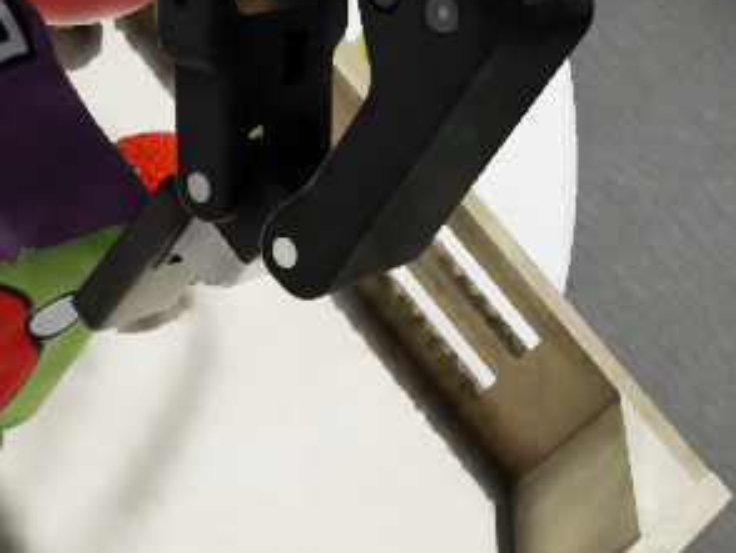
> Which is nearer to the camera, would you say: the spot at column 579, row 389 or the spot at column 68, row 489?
It looks like the spot at column 68, row 489 is nearer.
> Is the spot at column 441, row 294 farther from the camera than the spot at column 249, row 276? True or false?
true
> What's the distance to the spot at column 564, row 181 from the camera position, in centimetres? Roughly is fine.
Roughly 57 cm.
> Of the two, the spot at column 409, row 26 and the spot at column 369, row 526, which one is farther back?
That's the spot at column 369, row 526.
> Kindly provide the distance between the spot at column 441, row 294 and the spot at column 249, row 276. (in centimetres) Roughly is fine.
~19 cm
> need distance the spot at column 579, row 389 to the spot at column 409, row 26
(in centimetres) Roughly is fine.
It's about 23 cm.
